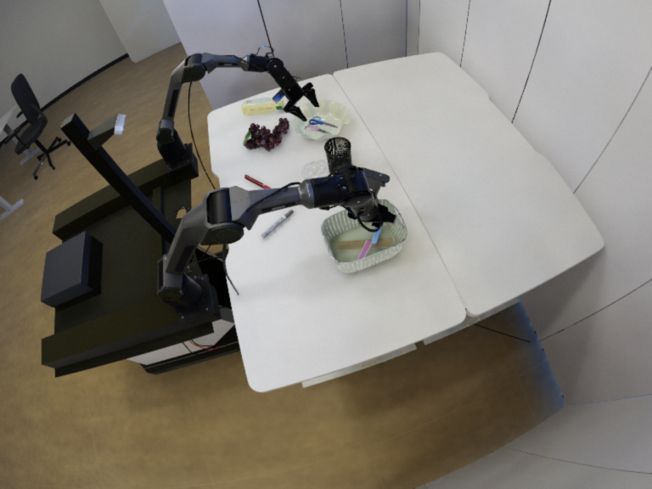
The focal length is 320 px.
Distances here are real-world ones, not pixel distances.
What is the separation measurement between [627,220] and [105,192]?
193.8cm

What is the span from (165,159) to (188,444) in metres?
1.377

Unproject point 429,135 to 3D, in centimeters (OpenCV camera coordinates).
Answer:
(37.8, -39.6, 108.2)

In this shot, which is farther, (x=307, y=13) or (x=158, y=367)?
(x=158, y=367)

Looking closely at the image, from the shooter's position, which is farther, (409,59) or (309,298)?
(409,59)

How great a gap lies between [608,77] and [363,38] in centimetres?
134.7

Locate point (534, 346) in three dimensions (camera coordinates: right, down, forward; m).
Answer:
(1.063, 0.522, 1.346)

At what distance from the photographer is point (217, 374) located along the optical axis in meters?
1.497

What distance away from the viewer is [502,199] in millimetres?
923

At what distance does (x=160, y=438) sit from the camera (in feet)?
4.418

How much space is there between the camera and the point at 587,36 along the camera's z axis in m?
0.568

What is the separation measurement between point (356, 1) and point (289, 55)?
47.4cm

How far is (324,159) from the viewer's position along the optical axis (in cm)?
108.1

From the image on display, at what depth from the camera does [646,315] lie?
0.647 meters

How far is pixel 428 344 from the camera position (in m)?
1.448

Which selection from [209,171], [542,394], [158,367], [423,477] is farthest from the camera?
[209,171]

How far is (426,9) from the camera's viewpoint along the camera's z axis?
129.1cm
